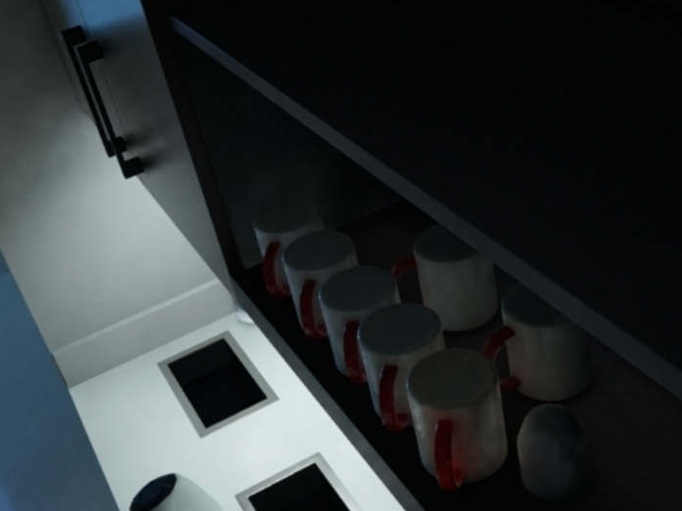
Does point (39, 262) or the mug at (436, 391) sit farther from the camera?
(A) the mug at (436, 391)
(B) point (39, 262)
B
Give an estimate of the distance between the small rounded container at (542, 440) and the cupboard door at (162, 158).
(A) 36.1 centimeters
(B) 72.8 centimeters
B
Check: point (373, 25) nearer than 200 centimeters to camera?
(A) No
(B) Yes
B
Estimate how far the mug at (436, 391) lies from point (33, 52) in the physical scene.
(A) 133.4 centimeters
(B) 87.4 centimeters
A
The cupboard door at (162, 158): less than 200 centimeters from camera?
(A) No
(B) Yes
B
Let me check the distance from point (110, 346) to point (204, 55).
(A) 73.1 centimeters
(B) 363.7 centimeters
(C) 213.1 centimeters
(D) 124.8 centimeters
D
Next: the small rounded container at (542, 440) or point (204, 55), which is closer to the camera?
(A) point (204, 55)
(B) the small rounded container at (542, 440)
B
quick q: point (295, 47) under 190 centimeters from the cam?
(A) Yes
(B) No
A
